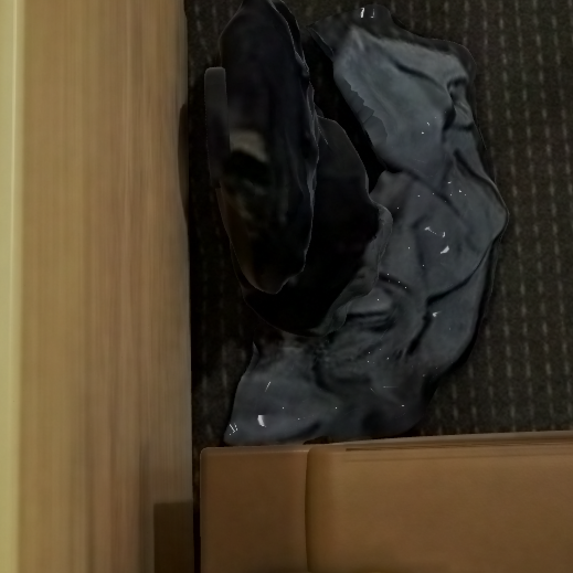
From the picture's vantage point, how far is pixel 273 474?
80.1cm

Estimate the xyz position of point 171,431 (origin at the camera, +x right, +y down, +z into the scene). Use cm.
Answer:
(-10.5, 13.2, 104.7)

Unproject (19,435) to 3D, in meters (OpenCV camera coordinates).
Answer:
(-0.116, 0.064, 0.498)

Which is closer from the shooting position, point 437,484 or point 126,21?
point 437,484

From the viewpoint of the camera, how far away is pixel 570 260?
4.881 feet

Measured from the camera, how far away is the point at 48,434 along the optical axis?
550 mm

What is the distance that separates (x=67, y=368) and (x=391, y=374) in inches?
34.21

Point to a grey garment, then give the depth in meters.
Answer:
[381,328], 1.426 meters

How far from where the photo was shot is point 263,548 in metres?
0.795

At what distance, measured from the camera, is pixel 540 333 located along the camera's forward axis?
4.832ft

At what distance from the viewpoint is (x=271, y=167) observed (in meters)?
1.140

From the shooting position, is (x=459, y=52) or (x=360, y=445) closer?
(x=360, y=445)

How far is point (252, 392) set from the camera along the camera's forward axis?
4.729 ft

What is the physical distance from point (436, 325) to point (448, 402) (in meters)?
0.106

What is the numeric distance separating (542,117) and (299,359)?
0.476 metres

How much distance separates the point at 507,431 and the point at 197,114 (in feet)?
1.953

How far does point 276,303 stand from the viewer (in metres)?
1.366

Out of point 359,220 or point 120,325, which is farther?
point 359,220
